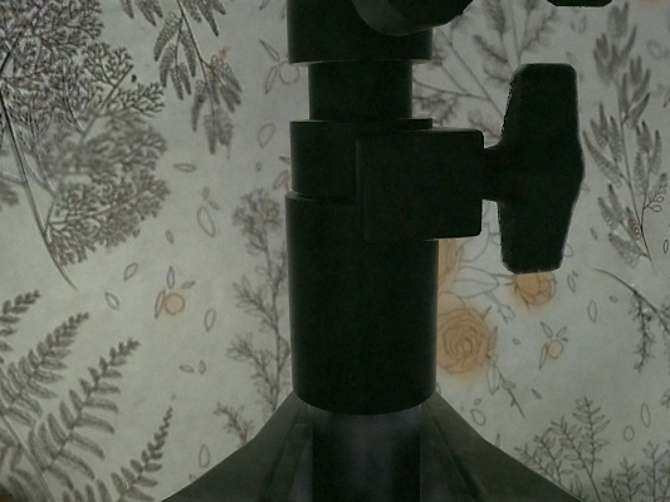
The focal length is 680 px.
The point at (570,182) lies at roughly 0.11 m from the camera.
Measured from the camera, the tripod stand at pixel (355,133) is 0.10 m away.
Between the point at (522,210) and the point at (654,153), the lens is nearest to the point at (522,210).
